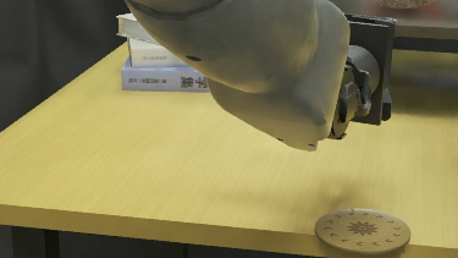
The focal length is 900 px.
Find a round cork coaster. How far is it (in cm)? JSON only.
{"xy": [348, 231], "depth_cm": 91.0}
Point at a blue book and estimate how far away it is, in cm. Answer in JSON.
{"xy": [167, 75], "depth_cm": 134.4}
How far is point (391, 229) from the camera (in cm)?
91.8
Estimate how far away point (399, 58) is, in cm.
157.4
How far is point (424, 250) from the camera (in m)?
0.898
